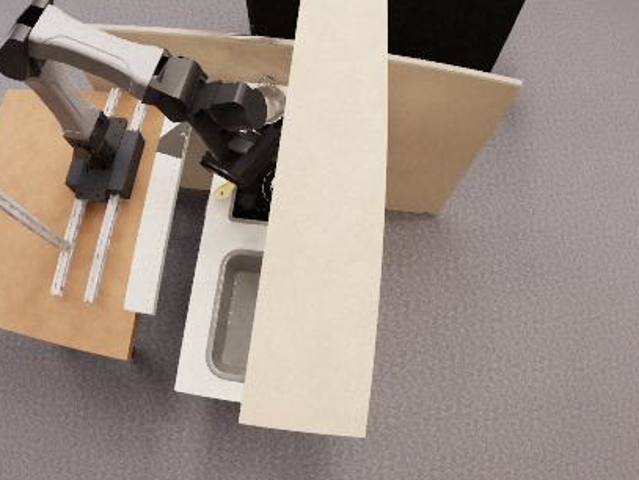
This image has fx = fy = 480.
**Question:** Is it the surface at (x=487, y=55) or the surface at (x=514, y=193) that's farther from the camera?
Options: the surface at (x=514, y=193) | the surface at (x=487, y=55)
**Answer:** the surface at (x=514, y=193)

**Question:** How far from the camera would you say the surface at (x=105, y=388) is?
Options: 276 centimetres | 558 centimetres | 68 centimetres | 137 centimetres
**Answer:** 137 centimetres

**Question:** Tell me the distance from the camera to the surface at (x=470, y=418).
Options: 609 centimetres | 1278 centimetres | 138 centimetres | 290 centimetres
**Answer:** 138 centimetres

**Question:** camera to the surface at (x=404, y=416) distance pls
Options: 213 centimetres | 138 centimetres
**Answer:** 138 centimetres

**Question:** Distance from camera: which is greater, the surface at (x=401, y=383) or the surface at (x=209, y=18)?
Options: the surface at (x=401, y=383) | the surface at (x=209, y=18)
**Answer:** the surface at (x=209, y=18)

**Question:** distance the surface at (x=487, y=55) and the surface at (x=209, y=18)
Options: 119 centimetres | 215 centimetres | 66 centimetres
**Answer:** 119 centimetres

